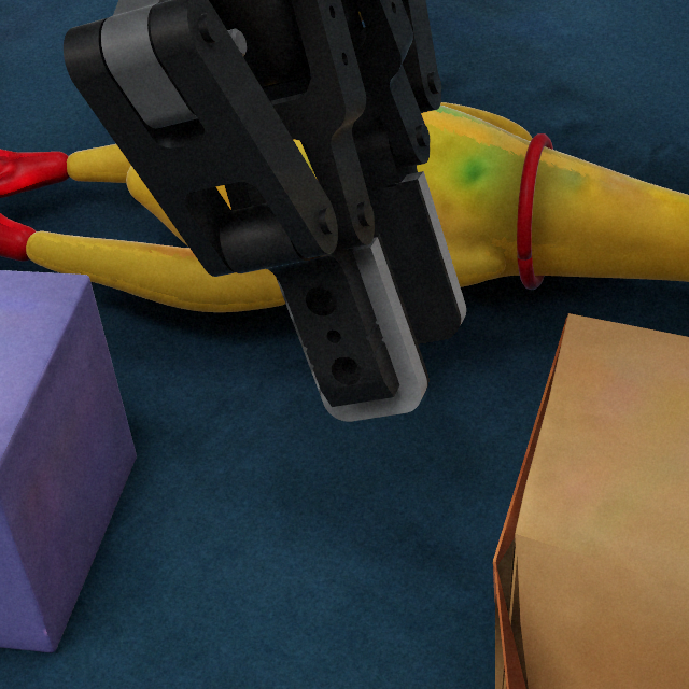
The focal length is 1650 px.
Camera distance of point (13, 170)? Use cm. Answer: 55.6
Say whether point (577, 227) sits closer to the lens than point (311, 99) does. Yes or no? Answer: no
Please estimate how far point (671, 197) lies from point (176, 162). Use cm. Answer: 23.4
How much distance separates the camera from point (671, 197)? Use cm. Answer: 48.7
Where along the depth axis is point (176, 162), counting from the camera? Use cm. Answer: 29.0
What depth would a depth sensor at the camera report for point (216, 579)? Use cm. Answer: 44.9
